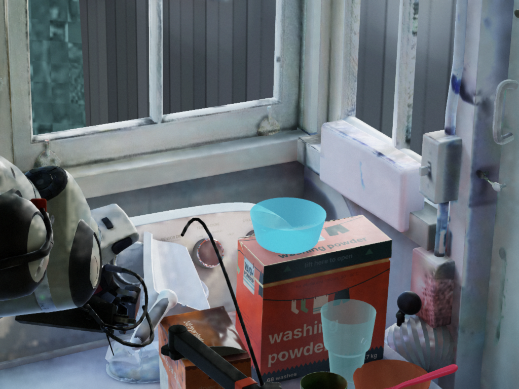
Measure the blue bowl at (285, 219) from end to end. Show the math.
Actual size: about 10.8 cm
Endpoints: (253, 225), (323, 225)
Size in pixels = 323 - 253 = 70 px
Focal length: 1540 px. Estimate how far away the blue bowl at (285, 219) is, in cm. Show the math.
Depth = focal length * actual size / size in pixels = 1540 * 10.8 / 70 = 237.6 cm
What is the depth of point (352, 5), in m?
2.80
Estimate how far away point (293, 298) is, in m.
2.39
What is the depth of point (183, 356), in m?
1.90
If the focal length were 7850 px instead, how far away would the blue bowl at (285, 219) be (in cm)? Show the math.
Depth = focal length * actual size / size in pixels = 7850 * 10.8 / 70 = 1211.1 cm
